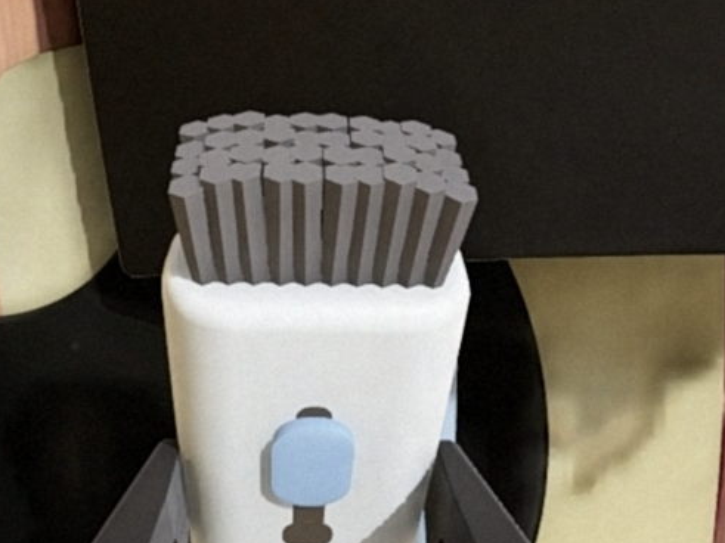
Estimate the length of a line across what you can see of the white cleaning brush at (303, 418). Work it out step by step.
True span ≈ 3.6 cm
Endpoints: (174, 409), (441, 428)
Span in pixels = √((441 − 174)² + (428 − 409)²) = 268 px
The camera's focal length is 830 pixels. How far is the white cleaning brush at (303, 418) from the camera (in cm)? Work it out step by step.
Depth = focal length × true span / span in pixels = 830 × 3.6 / 268 = 11.1 cm
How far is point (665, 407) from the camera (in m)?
0.21
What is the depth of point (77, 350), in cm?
21.2
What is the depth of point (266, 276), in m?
0.10
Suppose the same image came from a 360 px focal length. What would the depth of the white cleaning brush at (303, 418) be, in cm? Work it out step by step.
Depth = focal length × true span / span in pixels = 360 × 3.6 / 268 = 4.8 cm
